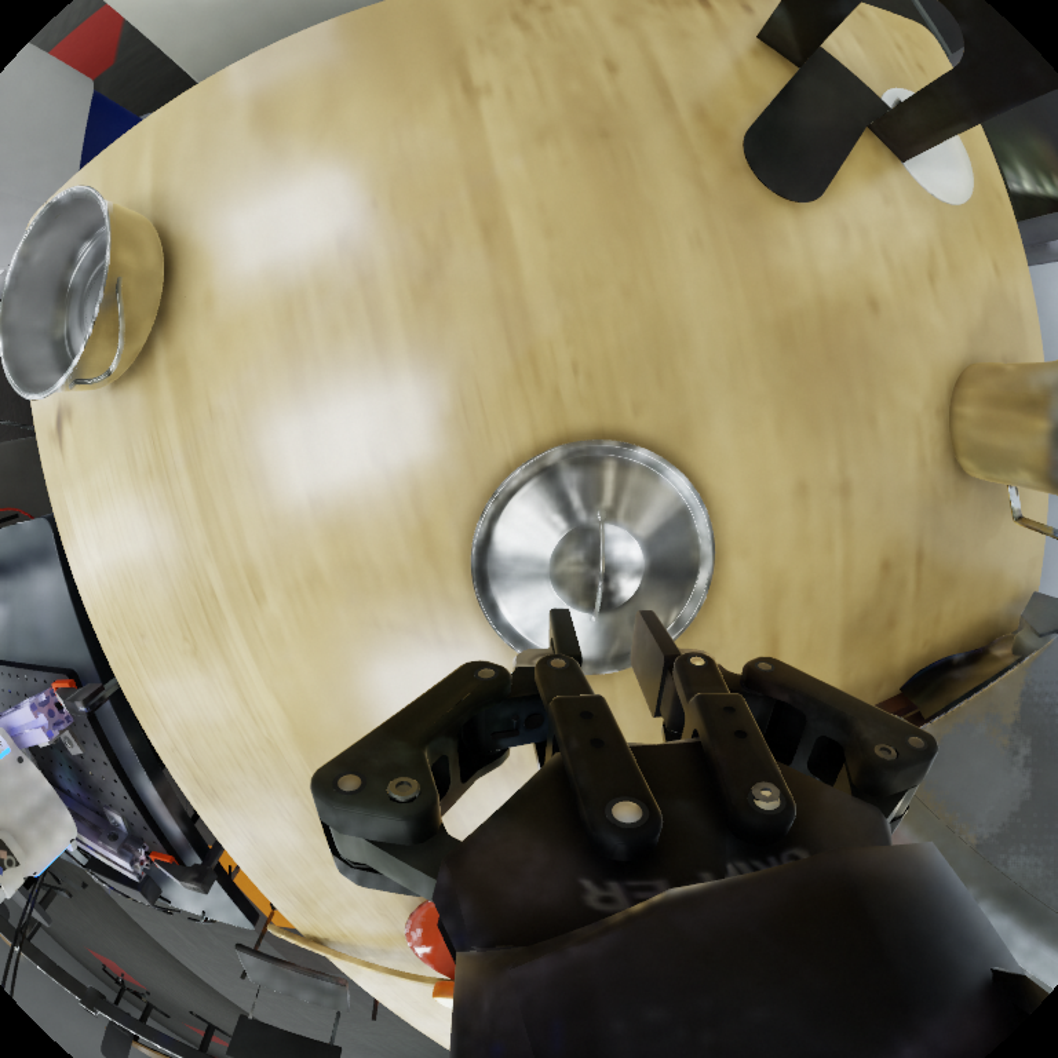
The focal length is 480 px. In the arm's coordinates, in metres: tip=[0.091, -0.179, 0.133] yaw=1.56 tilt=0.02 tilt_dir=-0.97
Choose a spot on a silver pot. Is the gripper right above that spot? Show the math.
Silver pot: at (66, 328)
Going straight down, the gripper lands at: (582, 572)
Offset right in the image: about -0.338 m
Offset up in the image: about 0.145 m
Image right, in the arm's axes = (cos(yaw), sin(yaw)) = (cos(1.56), sin(1.56)) = (0.011, 1.000)
Image up, in the arm's axes = (-sin(yaw), cos(yaw)) = (-1.000, 0.011)
Move = offset right * image right + offset up * image up = -0.338 * (0.011, 1.000) + 0.145 * (-1.000, 0.011) = (-0.149, -0.336) m
New position = tip + move = (0.091, -0.179) + (-0.149, -0.336) = (-0.058, -0.515) m
Length of the move = sqrt((-0.149)^2 + (-0.336)^2) = 0.368 m
Lined up (within 0.02 m)? 0.368 >= 0.02, so no
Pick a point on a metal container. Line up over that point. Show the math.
Metal container: at (1004, 423)
Going straight down, the gripper lands at: (582, 572)
Offset right in the image: about 0.230 m
Offset up in the image: about 0.099 m
Image right, in the arm's axes = (cos(yaw), sin(yaw)) = (cos(1.56), sin(1.56)) = (0.011, 1.000)
Image up, in the arm's axes = (-sin(yaw), cos(yaw)) = (-1.000, 0.011)
Move = offset right * image right + offset up * image up = 0.230 * (0.011, 1.000) + 0.099 * (-1.000, 0.011) = (-0.096, 0.231) m
New position = tip + move = (0.091, -0.179) + (-0.096, 0.231) = (-0.005, 0.052) m
Length of the move = sqrt((-0.096)^2 + 0.231^2) = 0.250 m
Lined up before the move (within 0.02 m)? 0.250 >= 0.02, so no
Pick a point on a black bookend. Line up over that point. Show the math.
Black bookend: at (813, 134)
Going straight down, the gripper lands at: (582, 572)
Offset right in the image: about 0.125 m
Offset up in the image: about 0.253 m
Image right, in the arm's axes = (cos(yaw), sin(yaw)) = (cos(1.56), sin(1.56)) = (0.011, 1.000)
Image up, in the arm's axes = (-sin(yaw), cos(yaw)) = (-1.000, 0.011)
Move = offset right * image right + offset up * image up = 0.125 * (0.011, 1.000) + 0.253 * (-1.000, 0.011) = (-0.252, 0.128) m
New position = tip + move = (0.091, -0.179) + (-0.252, 0.128) = (-0.161, -0.051) m
Length of the move = sqrt((-0.252)^2 + 0.128^2) = 0.283 m
Lined up before the move (within 0.02 m)? 0.283 >= 0.02, so no
